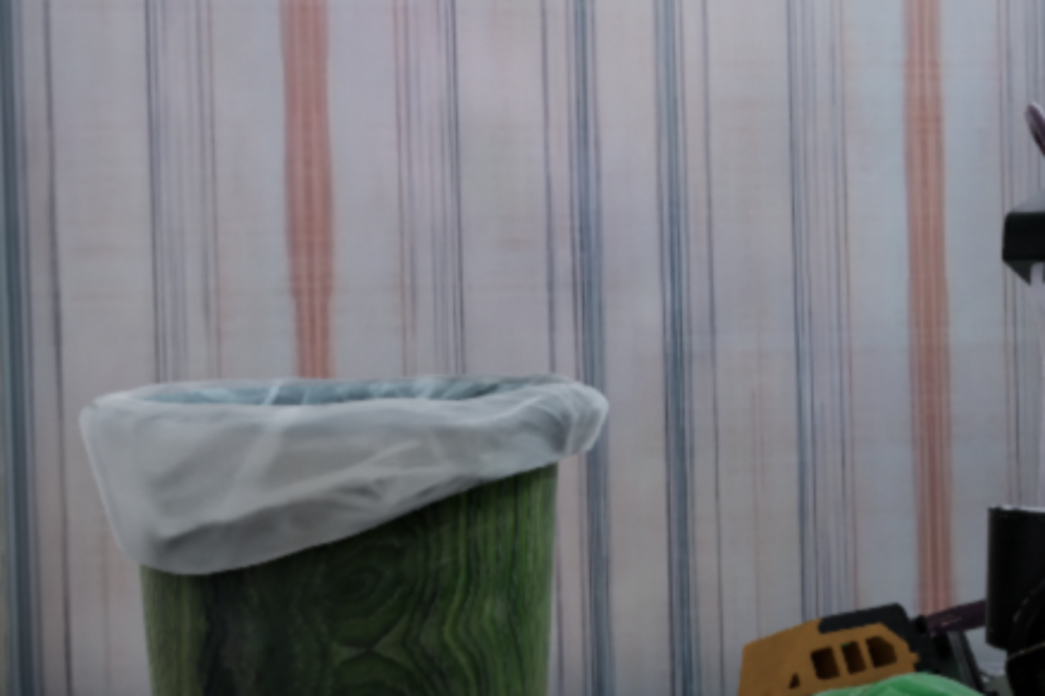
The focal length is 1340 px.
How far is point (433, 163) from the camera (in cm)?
107.5
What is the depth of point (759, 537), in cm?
112.4
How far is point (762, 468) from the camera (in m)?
1.124
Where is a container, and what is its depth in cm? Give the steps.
Pixel: (192, 475)
Edges: (98, 484), (583, 451)
Size in pixels = sqrt((583 - 98)^2 + (484 - 451)^2) = 486 px
Real size: about 22.5 cm
Distance from the camera = focal length * real size / size in pixels = 1340 * 22.5 / 486 = 62.0 cm
